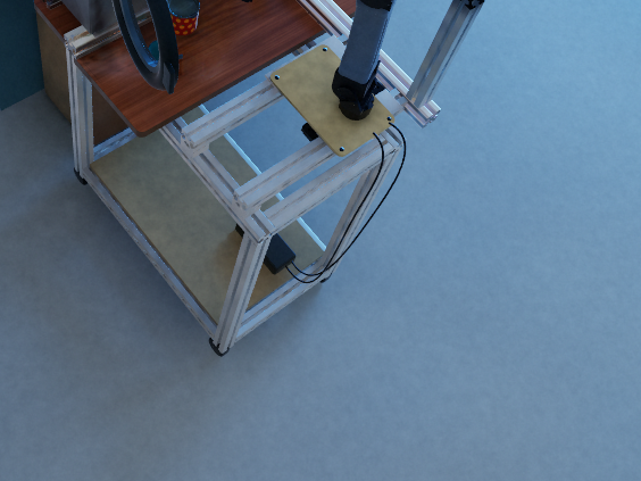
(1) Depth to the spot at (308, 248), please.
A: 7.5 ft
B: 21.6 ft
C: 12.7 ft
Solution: A
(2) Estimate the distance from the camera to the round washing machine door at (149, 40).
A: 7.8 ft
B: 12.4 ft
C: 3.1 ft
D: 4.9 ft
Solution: D
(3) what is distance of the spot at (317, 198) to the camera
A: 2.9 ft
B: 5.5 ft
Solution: B
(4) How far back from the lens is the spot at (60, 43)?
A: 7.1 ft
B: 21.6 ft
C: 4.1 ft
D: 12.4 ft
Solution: A
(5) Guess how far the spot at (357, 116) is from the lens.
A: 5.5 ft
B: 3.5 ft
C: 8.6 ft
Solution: A
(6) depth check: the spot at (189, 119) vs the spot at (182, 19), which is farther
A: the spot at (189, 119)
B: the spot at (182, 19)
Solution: A
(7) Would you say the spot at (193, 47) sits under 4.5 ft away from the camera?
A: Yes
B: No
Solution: B
